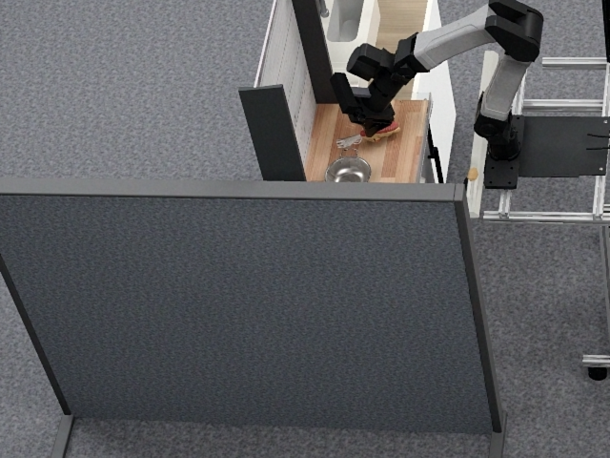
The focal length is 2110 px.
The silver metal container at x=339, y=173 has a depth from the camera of 4.52 m.
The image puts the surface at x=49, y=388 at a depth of 5.06 m.
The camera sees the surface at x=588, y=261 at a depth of 5.03 m.
